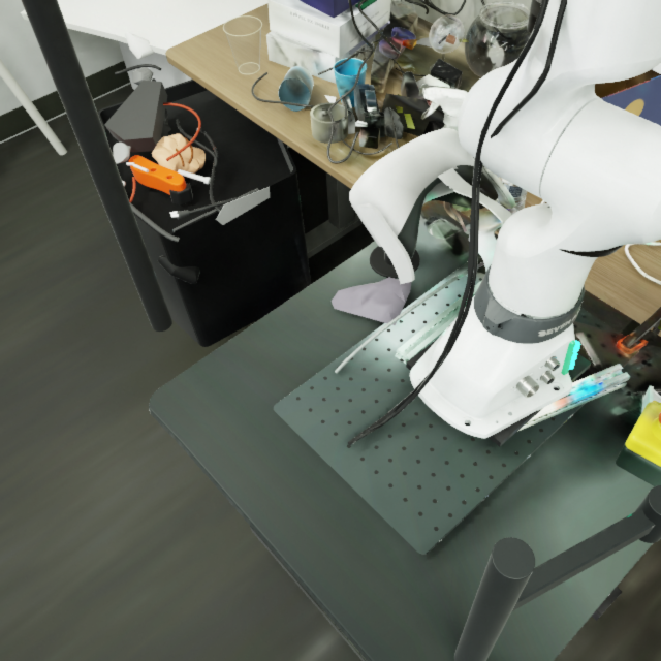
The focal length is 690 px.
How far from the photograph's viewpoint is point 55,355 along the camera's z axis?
6.511 feet

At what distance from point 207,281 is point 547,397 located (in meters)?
1.124

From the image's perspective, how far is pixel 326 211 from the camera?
7.584 ft

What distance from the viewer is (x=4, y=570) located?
1.599m

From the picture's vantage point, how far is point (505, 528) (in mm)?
848

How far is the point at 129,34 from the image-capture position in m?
2.171

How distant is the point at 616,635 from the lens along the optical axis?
144.9 cm

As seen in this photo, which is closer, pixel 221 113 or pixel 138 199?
pixel 138 199

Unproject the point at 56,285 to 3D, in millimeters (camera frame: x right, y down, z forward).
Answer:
(-856, -140, 2158)

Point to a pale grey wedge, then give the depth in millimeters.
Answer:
(363, 298), 1070 millimeters

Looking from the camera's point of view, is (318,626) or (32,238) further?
(32,238)

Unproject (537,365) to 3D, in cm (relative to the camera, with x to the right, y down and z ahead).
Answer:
(25.6, 4.3, 85.5)

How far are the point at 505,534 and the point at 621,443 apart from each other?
0.209 meters

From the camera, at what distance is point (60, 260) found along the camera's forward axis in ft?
7.301

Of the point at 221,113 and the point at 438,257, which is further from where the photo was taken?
the point at 221,113

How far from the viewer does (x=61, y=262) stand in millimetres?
2219

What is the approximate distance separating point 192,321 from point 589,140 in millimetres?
1409

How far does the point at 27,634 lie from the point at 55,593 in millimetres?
96
